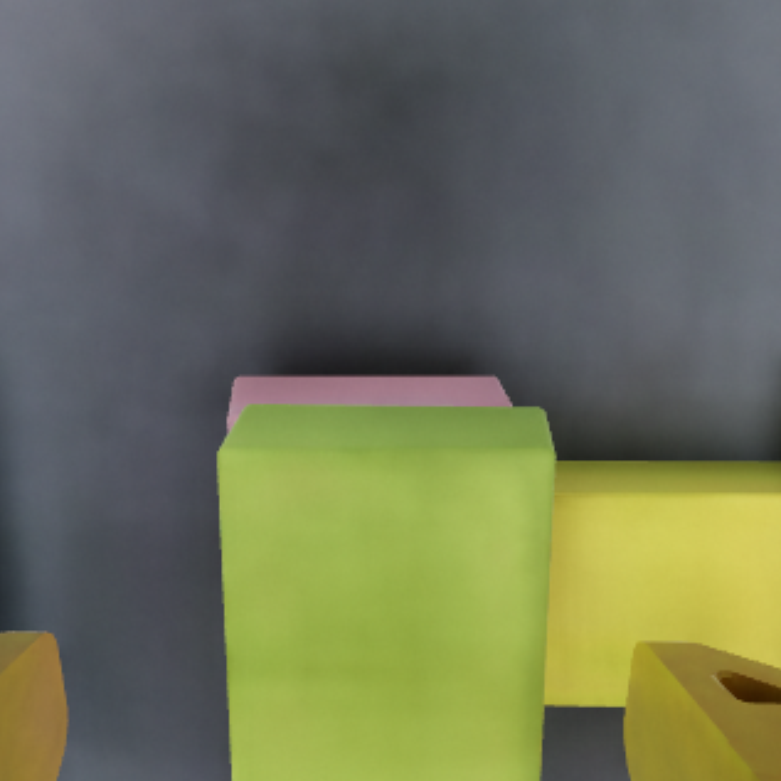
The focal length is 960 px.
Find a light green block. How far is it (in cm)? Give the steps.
Position in the image: (358, 521)
Edges: (226, 652), (546, 652)
Apparent span = 546 − 226 = 320 px
Physical span ≈ 3.0 cm
Depth = focal length × physical span ÷ apparent span = 960 × 3.0 ÷ 320 = 9.0 cm
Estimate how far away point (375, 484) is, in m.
0.088
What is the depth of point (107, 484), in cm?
13.0
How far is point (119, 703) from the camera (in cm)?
13.8
